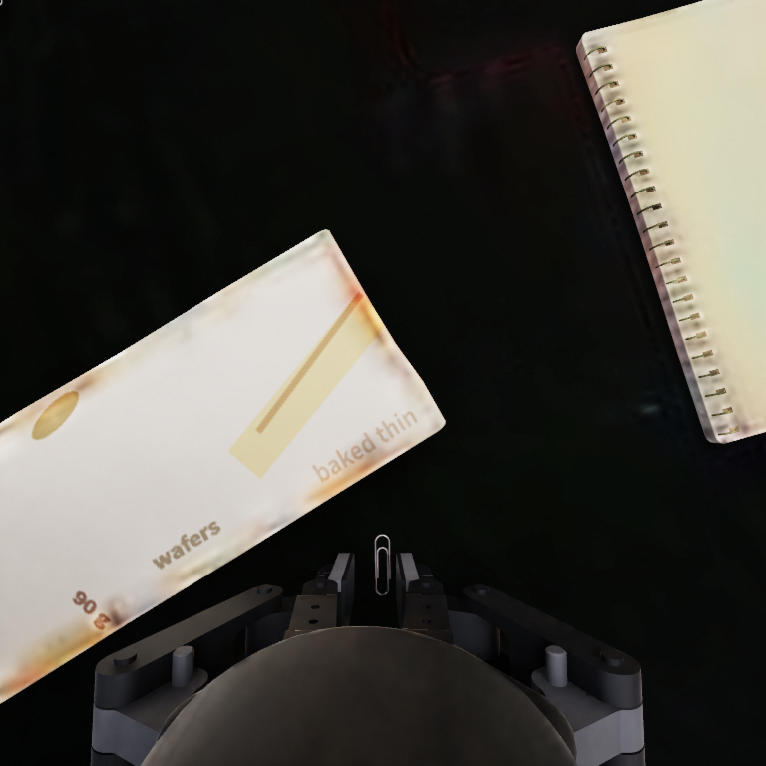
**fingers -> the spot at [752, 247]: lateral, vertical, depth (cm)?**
right 18cm, then up 15cm, then forward 1cm

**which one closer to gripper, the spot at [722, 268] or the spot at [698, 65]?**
the spot at [722, 268]

